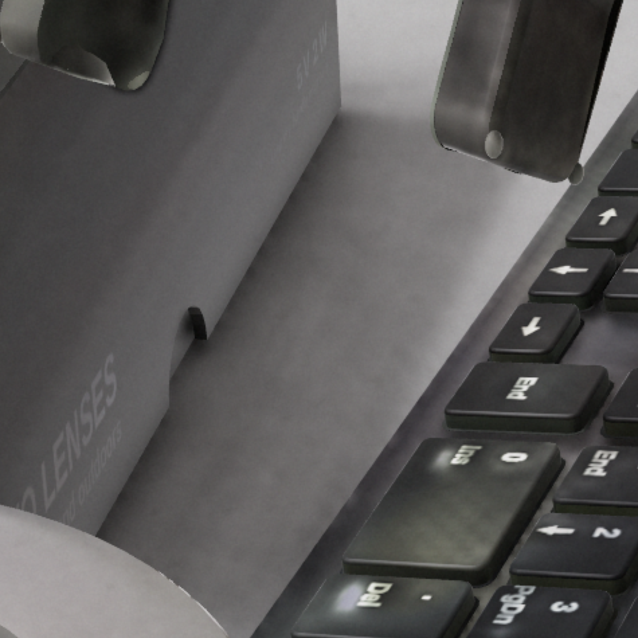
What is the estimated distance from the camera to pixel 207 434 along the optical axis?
1.715 ft

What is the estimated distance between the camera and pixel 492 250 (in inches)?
22.48

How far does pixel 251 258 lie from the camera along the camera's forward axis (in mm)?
568

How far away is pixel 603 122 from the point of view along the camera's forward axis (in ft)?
2.007

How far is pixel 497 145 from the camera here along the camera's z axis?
36.5 centimetres

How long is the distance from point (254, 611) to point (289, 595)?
0.51 inches

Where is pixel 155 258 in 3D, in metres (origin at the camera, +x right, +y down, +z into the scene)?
(-0.023, -0.009, 0.515)

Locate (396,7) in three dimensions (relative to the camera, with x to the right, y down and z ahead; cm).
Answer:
(1.4, -5.7, 66.1)

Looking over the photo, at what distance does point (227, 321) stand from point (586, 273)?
0.057 m

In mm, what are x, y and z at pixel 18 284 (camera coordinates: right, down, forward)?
(-38, -4, 455)

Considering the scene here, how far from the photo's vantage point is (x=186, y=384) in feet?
1.760

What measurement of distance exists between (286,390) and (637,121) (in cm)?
9.3

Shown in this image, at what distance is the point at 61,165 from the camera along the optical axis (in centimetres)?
46.9

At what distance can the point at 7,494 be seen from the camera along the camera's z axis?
45.7cm

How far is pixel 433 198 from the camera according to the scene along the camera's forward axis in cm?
58.9
